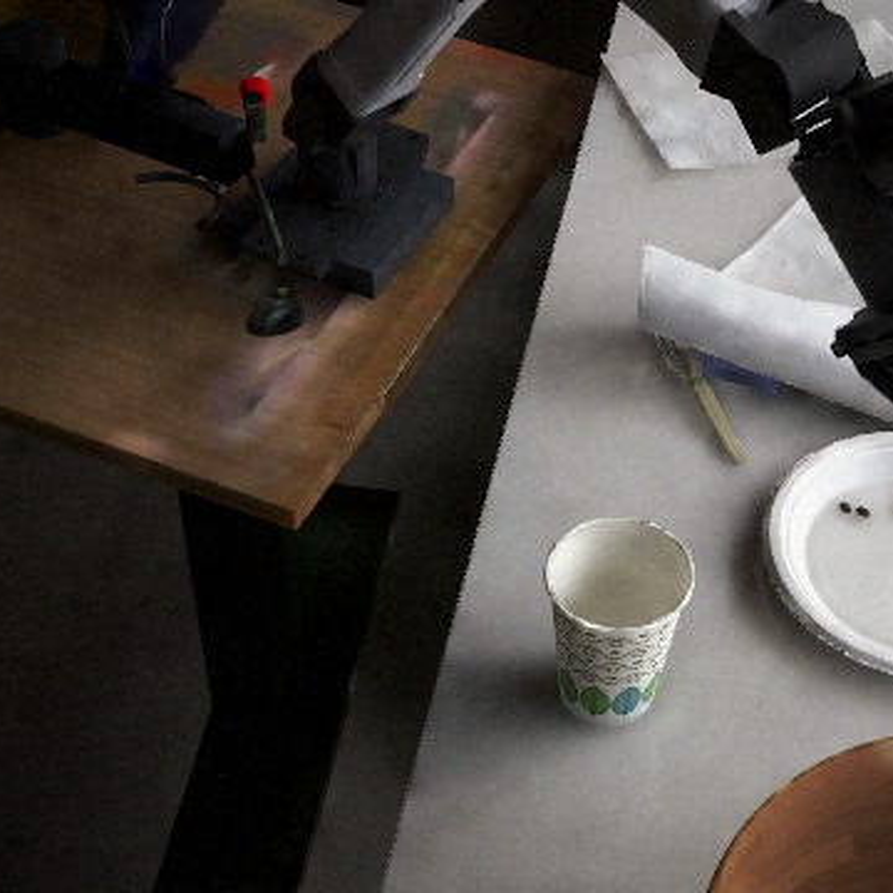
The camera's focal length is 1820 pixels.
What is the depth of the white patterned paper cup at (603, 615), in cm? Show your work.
Physical size: about 12.9 cm
Opposite edges: (569, 709), (639, 519)
Apparent size = sqrt((639 - 569)^2 + (709 - 519)^2) = 202 px
Distance = focal length * physical size / apparent size = 1820 * 12.9 / 202 = 116.2 cm
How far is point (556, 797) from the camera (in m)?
1.093
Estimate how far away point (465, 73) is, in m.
1.700
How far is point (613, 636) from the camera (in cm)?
104.9
